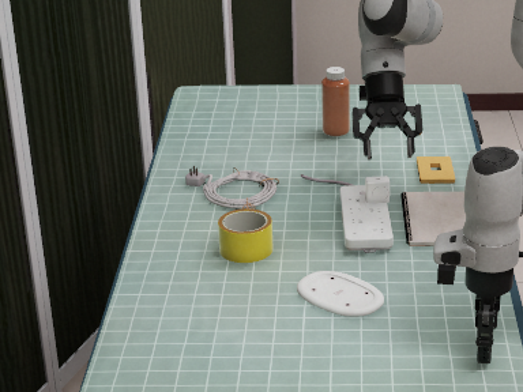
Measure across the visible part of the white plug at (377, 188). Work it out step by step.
Actual size ~ 5.1 cm
Edges: (377, 176), (377, 202)
Size in pixels = 202 - 176 = 26 px
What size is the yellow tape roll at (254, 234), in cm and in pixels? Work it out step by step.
Actual size ~ 9.8 cm
Edges: (217, 235), (272, 235)
Size in pixels = 272 - 217 = 55 px
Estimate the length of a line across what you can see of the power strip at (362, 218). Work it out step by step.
Actual size ~ 9.3 cm
Edges: (342, 221), (389, 216)
Size in pixels = sqrt((389 - 342)**2 + (221 - 216)**2) = 47 px
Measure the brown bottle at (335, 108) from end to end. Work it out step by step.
Actual size ~ 12.7 cm
Edges: (335, 80), (335, 135)
Size in pixels = 135 - 80 = 55 px
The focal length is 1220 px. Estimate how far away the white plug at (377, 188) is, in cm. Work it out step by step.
Distance from the camera = focal length * actual size / size in pixels = 1220 * 5.1 / 26 = 239.3 cm
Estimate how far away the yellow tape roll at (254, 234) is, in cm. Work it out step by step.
Distance from the camera = focal length * actual size / size in pixels = 1220 * 9.8 / 55 = 217.4 cm
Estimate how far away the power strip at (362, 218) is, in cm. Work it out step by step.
Distance from the camera = focal length * actual size / size in pixels = 1220 * 9.3 / 47 = 241.4 cm
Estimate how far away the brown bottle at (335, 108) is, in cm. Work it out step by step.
Distance from the camera = focal length * actual size / size in pixels = 1220 * 12.7 / 55 = 281.7 cm
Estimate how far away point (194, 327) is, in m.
2.026
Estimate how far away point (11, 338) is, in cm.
282.3
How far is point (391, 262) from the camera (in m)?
2.219
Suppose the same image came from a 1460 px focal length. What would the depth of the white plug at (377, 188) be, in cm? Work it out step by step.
Distance from the camera = focal length * actual size / size in pixels = 1460 * 5.1 / 26 = 286.4 cm
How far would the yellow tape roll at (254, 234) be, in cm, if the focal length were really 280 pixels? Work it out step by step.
Distance from the camera = focal length * actual size / size in pixels = 280 * 9.8 / 55 = 49.9 cm
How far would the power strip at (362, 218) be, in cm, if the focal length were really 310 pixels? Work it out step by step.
Distance from the camera = focal length * actual size / size in pixels = 310 * 9.3 / 47 = 61.3 cm
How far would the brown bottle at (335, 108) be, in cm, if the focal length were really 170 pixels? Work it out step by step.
Distance from the camera = focal length * actual size / size in pixels = 170 * 12.7 / 55 = 39.3 cm
